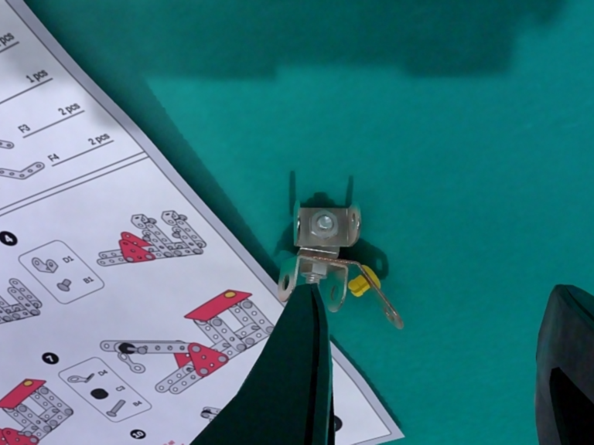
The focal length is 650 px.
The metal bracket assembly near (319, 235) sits 15.2 centimeters from the camera.
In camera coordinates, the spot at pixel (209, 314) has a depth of 17.4 centimeters.
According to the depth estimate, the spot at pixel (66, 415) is 20.0 centimeters from the camera.
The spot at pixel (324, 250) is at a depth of 15.5 centimeters.
